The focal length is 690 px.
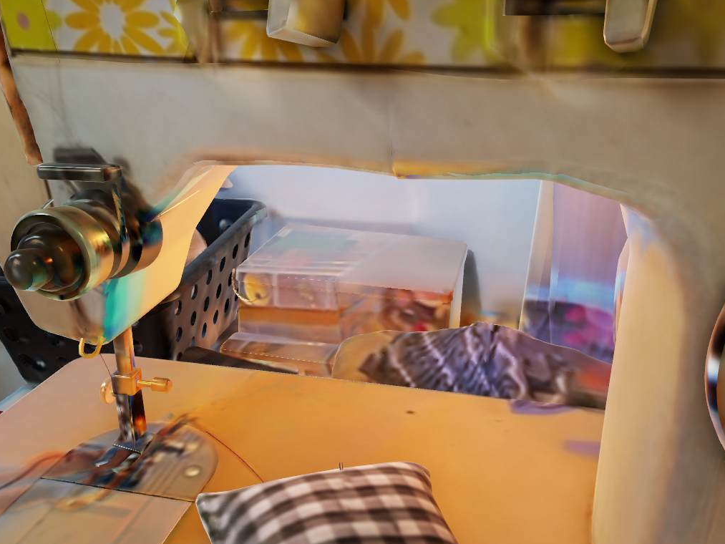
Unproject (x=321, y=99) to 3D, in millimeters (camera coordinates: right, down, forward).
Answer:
(-9, -40, 160)

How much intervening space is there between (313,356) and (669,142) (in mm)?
308

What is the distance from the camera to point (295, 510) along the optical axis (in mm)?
195

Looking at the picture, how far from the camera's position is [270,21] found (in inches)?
5.43

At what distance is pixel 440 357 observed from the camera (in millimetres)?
363

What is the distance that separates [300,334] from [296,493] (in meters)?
0.246

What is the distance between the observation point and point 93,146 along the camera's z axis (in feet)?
0.619

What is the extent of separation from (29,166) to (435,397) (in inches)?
7.86

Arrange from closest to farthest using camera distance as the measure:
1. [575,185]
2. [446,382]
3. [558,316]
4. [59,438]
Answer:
[575,185], [59,438], [446,382], [558,316]

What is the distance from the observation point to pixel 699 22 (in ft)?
0.428

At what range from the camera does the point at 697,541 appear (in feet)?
0.568

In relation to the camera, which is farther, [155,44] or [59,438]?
[59,438]

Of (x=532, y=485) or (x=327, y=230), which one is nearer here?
(x=532, y=485)

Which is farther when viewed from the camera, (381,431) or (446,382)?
(446,382)

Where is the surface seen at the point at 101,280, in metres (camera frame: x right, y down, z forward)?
(-0.071, 0.002, 0.185)

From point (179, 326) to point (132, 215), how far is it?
0.241 metres

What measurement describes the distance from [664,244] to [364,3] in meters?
0.086

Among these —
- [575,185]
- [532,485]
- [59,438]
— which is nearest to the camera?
[575,185]

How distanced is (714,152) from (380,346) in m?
0.257

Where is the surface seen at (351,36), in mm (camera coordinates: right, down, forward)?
(-2, -51, 151)

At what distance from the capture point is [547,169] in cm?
15.0

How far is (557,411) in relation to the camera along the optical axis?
30.9 centimetres

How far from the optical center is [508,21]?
0.140 m
